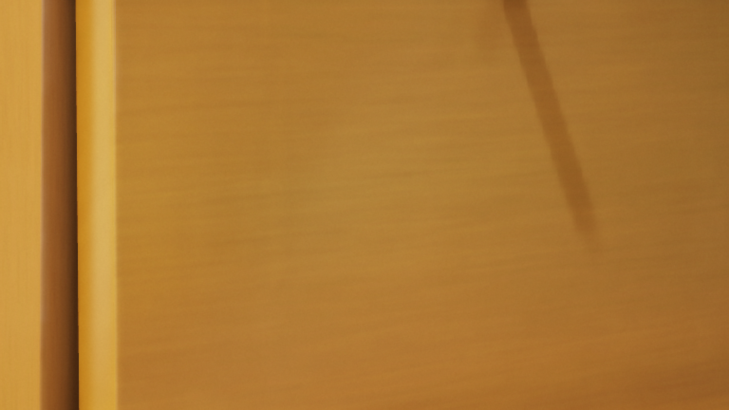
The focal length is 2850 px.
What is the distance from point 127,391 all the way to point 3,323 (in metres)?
0.043

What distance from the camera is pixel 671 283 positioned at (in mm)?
1001

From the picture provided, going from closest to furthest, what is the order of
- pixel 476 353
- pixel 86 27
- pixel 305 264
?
pixel 86 27, pixel 305 264, pixel 476 353

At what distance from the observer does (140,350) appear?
811mm

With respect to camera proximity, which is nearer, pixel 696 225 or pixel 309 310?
pixel 309 310

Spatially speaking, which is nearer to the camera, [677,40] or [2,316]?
[2,316]

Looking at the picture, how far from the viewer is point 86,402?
2.667ft

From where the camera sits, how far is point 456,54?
90.8cm

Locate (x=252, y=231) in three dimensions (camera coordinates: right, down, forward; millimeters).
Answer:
(-33, 8, 843)

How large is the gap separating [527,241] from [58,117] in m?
0.196

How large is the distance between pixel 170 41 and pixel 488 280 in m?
0.163

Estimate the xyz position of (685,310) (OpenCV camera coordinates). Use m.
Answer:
(0.114, 0.037, 1.009)

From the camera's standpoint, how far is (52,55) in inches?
31.71

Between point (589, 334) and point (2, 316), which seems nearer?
point (2, 316)

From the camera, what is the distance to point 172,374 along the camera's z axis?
82.1cm

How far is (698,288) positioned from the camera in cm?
101.4

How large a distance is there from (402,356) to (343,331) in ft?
0.097

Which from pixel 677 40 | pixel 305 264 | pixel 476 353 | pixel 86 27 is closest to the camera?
pixel 86 27

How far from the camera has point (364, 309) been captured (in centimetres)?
88.2

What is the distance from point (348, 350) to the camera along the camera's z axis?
2.878 ft

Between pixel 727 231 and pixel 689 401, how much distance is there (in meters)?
0.064

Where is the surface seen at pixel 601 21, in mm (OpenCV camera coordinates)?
(80, -62, 964)

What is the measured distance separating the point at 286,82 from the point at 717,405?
0.837ft
